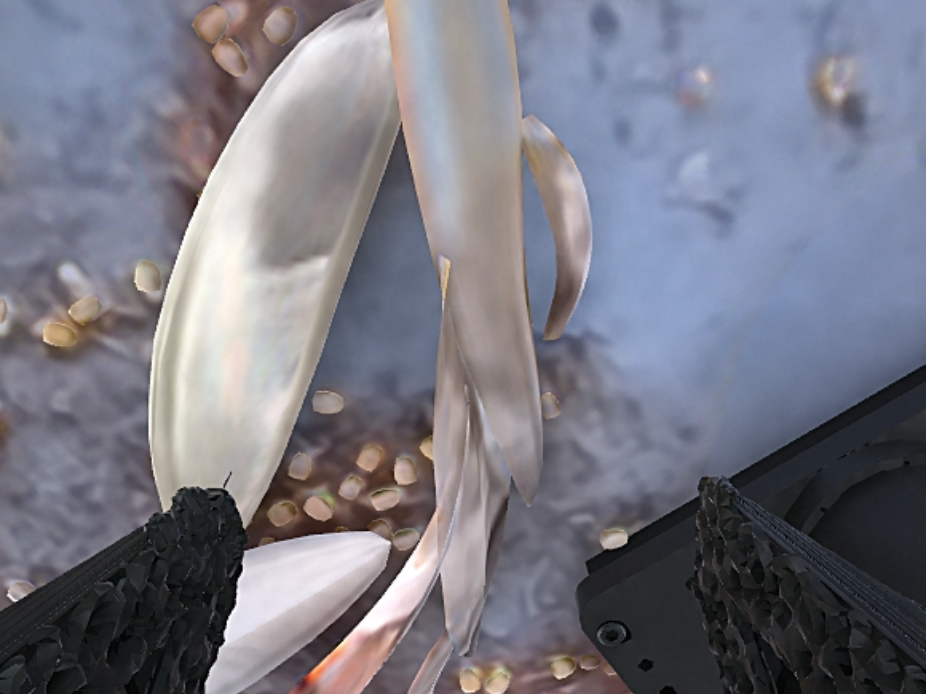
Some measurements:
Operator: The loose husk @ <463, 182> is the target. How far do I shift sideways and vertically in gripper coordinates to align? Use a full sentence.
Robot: In the gripper's frame, pointing the fingers straight at the loose husk @ <463, 182> calls for a shift of 0.001 m left and 0.039 m up.
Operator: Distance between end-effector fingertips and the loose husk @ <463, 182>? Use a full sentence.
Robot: The Euclidean distance from the gripper fingertips to the loose husk @ <463, 182> is 0.073 m.
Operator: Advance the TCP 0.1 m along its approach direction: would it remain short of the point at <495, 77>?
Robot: nope
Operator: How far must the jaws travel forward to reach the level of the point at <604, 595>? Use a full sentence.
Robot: In the pointing direction, the distance still to close between the jaws and the point at <604, 595> is 0.061 m.
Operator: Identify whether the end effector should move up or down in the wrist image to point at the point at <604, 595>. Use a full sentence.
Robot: Going by the hand-eye camera, the hand must shift toward the point at <604, 595> down.
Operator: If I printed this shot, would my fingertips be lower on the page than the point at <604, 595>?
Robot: Nope.
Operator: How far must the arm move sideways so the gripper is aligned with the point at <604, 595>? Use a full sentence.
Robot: Centering the tool tip on the point at <604, 595> calls for a sideways translation of 0.042 m right.
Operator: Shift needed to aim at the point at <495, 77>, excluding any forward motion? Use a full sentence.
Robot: Getting the TCP in line with the point at <495, 77> takes 0.006 m right and 0.062 m up.
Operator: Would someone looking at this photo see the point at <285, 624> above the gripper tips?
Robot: Nope.
